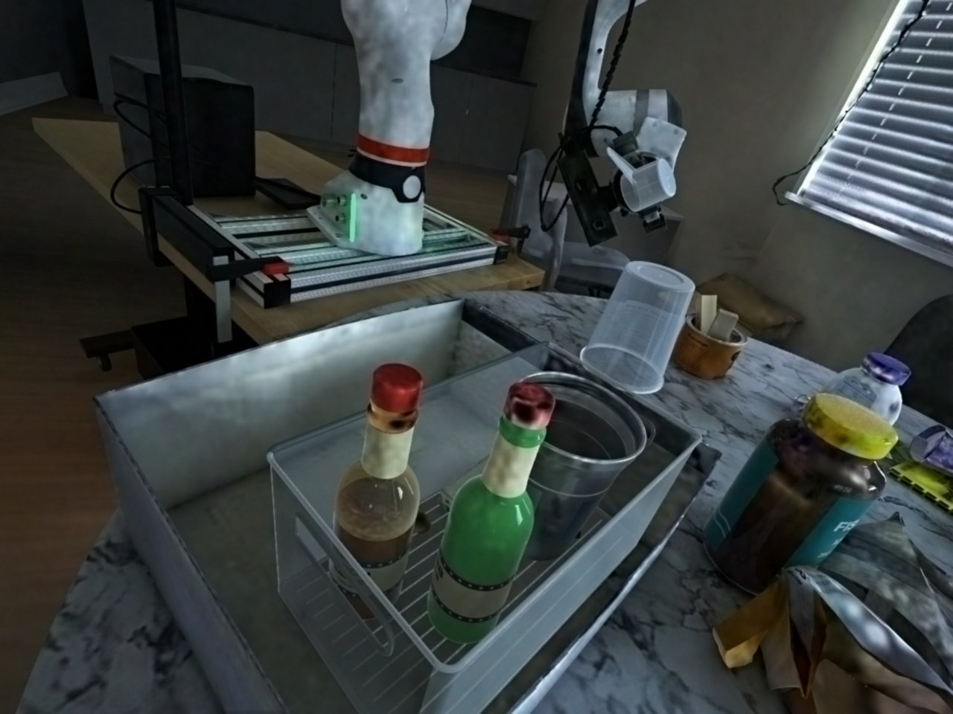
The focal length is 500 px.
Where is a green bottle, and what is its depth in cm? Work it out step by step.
Location: (471, 590)
Opposite edges: (447, 517), (527, 543)
Span in pixels = √((527 - 447)² + (543 - 517)²) = 84 px
Physical span ≈ 4.7 cm
Distance = focal length × physical span / span in pixels = 500 × 4.7 / 84 = 28.0 cm
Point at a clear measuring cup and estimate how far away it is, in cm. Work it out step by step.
Location: (642, 181)
Opposite edges: (621, 180), (667, 163)
Span in pixels = √((667 - 621)² + (180 - 163)²) = 49 px
Physical span ≈ 5.3 cm
Distance = focal length × physical span / span in pixels = 500 × 5.3 / 49 = 54.1 cm
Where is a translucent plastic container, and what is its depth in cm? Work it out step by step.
Location: (646, 330)
Opposite edges: (606, 306), (675, 341)
Span in pixels = √((675 - 606)² + (341 - 306)²) = 77 px
Physical span ≈ 9.4 cm
Distance = focal length × physical span / span in pixels = 500 × 9.4 / 77 = 61.0 cm
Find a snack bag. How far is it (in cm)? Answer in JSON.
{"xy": [798, 634], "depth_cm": 29.5}
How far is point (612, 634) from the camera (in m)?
0.353
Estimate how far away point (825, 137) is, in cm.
195.1
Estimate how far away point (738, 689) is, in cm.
33.8
